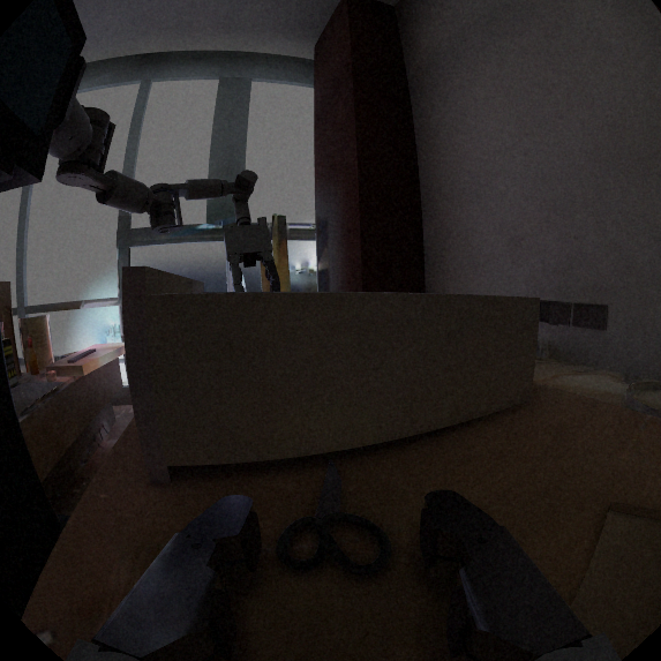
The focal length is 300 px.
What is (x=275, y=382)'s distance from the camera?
0.243 meters

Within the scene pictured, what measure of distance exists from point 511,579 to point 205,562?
0.114m

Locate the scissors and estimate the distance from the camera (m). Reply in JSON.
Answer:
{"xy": [320, 520], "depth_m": 0.182}

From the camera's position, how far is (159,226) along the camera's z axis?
78.5 cm

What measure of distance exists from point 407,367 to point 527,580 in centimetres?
22.4

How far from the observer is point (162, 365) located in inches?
8.36

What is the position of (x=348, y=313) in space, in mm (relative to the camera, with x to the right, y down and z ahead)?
(15, -15, 255)

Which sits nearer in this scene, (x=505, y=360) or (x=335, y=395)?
(x=335, y=395)

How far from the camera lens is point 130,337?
0.202 metres

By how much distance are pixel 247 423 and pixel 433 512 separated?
16.3cm

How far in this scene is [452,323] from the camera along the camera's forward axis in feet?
0.959

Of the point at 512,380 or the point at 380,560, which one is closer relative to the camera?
the point at 380,560

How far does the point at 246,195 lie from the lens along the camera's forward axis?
1008mm

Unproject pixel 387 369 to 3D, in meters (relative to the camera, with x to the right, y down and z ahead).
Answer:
(0.051, 0.036, 0.274)

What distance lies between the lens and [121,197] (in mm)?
599

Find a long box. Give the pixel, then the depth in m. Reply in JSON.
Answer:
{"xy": [200, 358], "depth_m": 0.222}

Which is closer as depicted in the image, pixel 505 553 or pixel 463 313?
pixel 505 553

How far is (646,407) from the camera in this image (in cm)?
33.9

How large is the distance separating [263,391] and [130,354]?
0.368 ft
